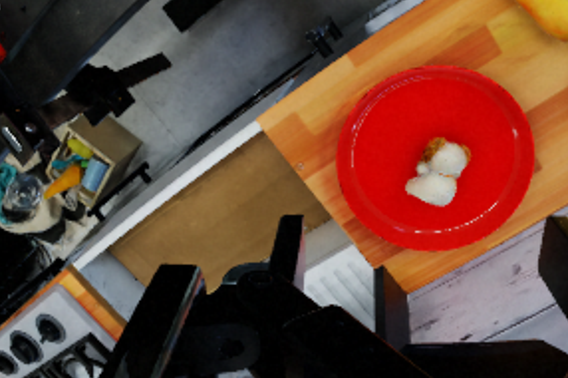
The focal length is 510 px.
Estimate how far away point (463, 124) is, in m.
0.46
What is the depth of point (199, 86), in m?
1.03
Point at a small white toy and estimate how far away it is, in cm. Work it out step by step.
Position in the image: (443, 176)
Opposite edges: (425, 200), (450, 143)
Size in pixels = √((450 - 425)² + (200 - 143)²) = 62 px
Actual size ≈ 5.5 cm
Distance from the camera = focal length × actual size / size in pixels = 510 × 5.5 / 62 = 45.2 cm
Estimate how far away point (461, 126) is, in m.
0.46
